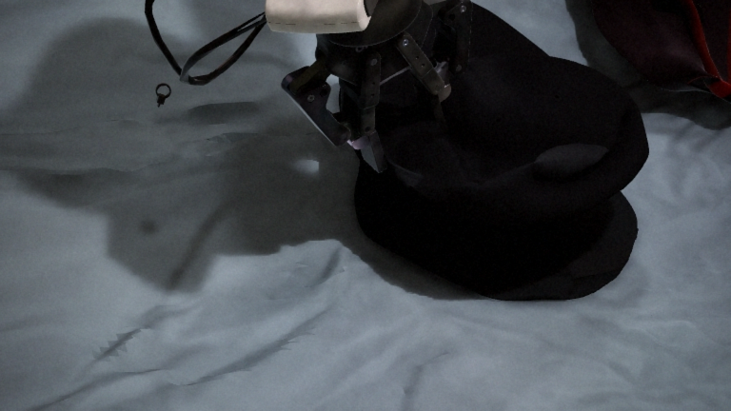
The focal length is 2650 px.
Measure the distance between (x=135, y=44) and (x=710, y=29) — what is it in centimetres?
45.2

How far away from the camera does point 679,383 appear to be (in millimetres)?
1825

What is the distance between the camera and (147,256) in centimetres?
183.1

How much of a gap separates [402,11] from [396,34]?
0.017 meters

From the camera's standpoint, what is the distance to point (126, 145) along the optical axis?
1.908 metres

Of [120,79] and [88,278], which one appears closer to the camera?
[88,278]

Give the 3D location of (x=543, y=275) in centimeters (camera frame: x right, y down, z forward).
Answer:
(12.7, 5.0, 189.1)

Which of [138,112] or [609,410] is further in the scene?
[138,112]

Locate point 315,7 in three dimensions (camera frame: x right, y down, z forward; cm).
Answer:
(-3.1, -12.3, 163.8)

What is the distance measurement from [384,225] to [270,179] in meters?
0.089

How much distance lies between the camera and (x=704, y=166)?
2012mm

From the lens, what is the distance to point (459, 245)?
6.219 feet

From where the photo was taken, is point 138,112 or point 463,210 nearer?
point 463,210

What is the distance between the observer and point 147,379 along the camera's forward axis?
68.79 inches

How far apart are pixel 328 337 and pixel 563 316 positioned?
0.559 feet

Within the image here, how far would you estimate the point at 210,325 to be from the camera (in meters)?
1.811

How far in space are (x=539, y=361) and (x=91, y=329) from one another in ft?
1.005

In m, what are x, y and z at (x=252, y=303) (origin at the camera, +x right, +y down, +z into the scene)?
(-0.078, 0.068, 1.835)

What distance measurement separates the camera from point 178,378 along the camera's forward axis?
1.763 meters

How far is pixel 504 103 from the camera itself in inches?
72.74

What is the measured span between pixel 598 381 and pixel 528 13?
0.399m
